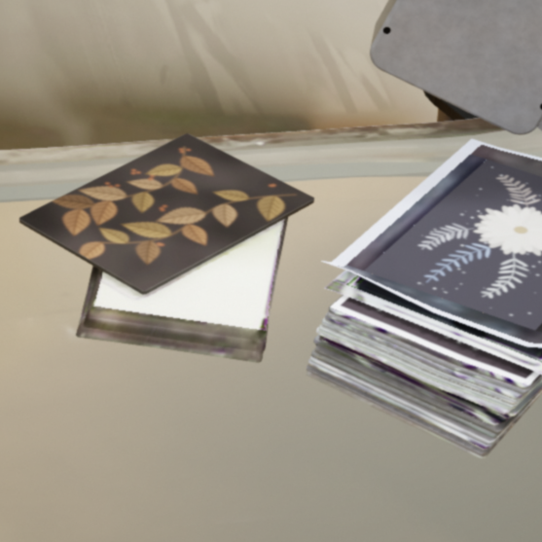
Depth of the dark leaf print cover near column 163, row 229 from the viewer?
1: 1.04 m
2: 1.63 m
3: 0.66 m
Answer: 2
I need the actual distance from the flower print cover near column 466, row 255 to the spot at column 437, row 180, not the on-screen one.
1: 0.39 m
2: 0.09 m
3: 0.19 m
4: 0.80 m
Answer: 2
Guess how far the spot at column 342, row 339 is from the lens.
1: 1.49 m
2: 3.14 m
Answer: 1
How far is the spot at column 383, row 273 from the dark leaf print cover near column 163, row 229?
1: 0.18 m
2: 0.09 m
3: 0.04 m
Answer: 1
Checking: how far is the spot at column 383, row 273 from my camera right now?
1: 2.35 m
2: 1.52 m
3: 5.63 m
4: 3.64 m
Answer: 2
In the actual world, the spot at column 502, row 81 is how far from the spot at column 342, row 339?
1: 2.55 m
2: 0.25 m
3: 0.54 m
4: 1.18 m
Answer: 2
